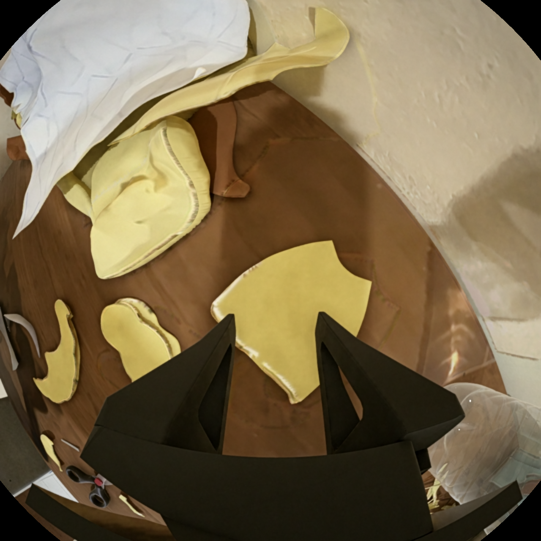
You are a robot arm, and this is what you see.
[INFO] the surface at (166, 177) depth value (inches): 6
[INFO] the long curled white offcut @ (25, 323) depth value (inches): 7
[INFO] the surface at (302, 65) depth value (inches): 4
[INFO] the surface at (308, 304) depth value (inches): 6
